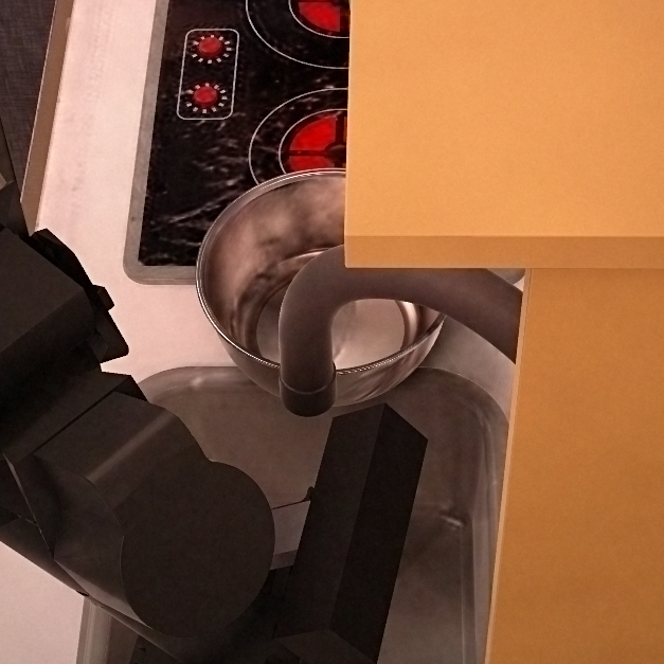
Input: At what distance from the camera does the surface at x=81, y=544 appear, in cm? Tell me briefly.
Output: That's 55.3 centimeters.
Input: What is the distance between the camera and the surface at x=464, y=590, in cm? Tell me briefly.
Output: It's 80.3 centimeters away.
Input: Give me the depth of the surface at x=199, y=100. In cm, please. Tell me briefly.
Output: Approximately 89.9 centimeters.
